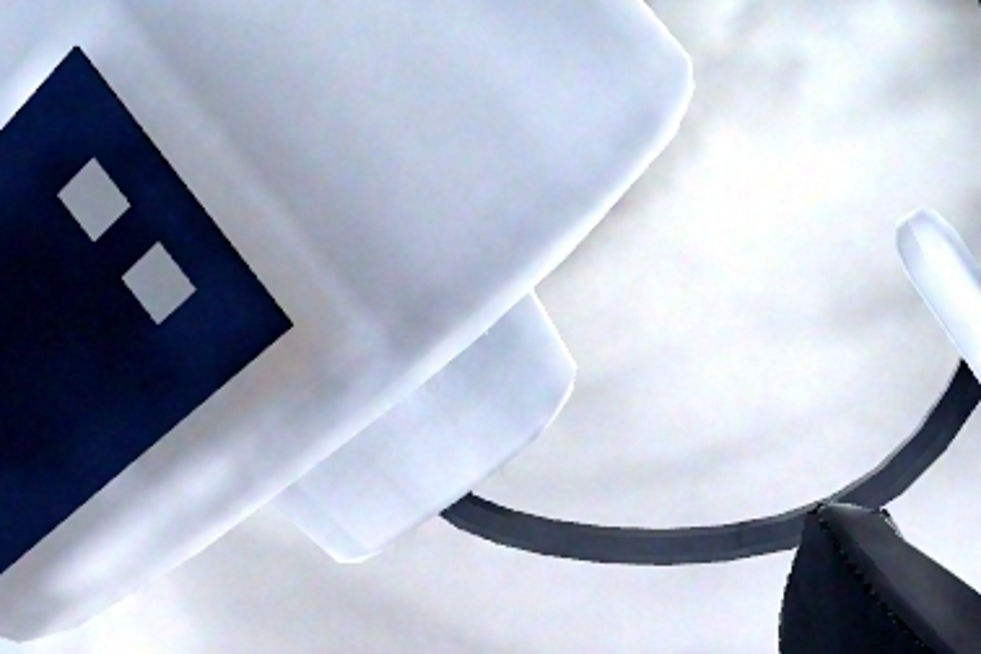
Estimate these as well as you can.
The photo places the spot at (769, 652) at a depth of 27.2 cm.
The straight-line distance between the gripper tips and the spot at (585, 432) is 18.2 cm.
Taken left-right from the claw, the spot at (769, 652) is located 9.3 cm to the right.
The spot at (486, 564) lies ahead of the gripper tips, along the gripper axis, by 13.4 cm.
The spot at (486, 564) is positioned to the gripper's right.
